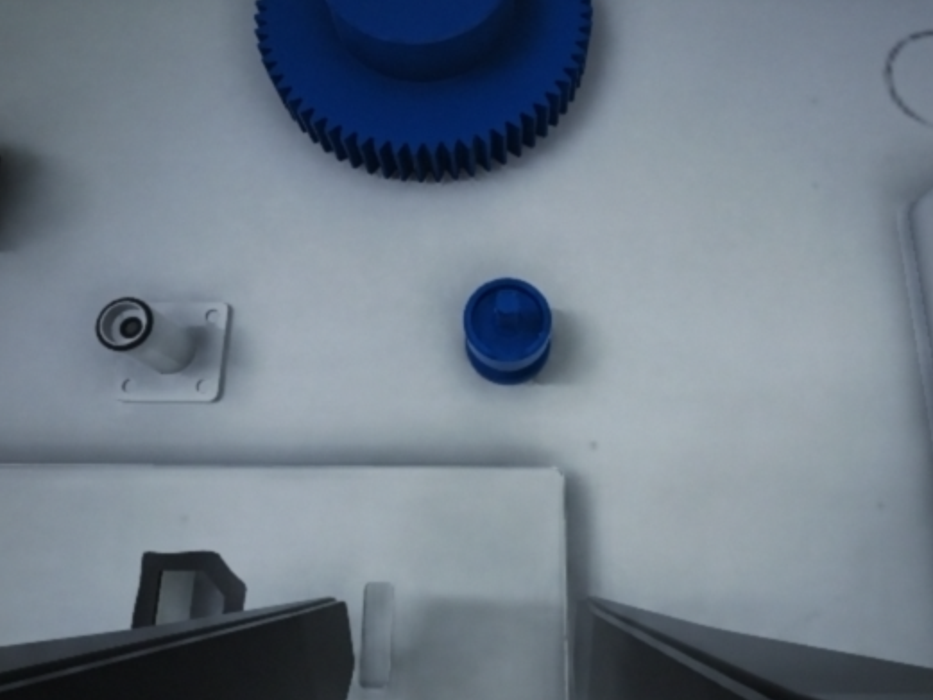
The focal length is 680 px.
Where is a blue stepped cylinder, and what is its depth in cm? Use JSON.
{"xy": [493, 344], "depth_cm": 10.4}
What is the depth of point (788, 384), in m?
0.12
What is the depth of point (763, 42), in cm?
13.5
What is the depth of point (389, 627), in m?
0.10
